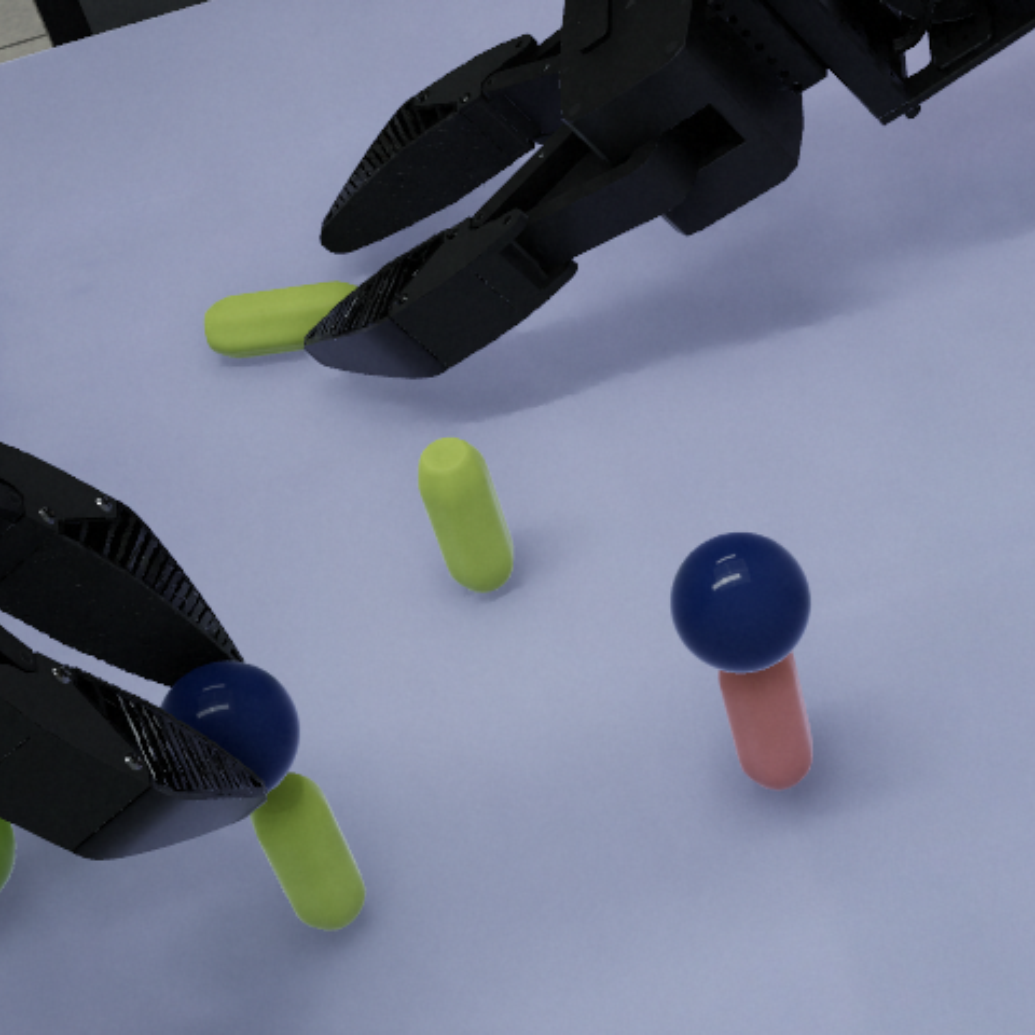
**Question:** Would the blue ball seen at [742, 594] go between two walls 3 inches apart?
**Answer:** yes

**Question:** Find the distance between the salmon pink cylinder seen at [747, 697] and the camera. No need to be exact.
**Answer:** 25 inches

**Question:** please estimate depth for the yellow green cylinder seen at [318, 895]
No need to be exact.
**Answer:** 26 inches

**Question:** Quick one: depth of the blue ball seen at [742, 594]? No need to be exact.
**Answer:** 24 inches

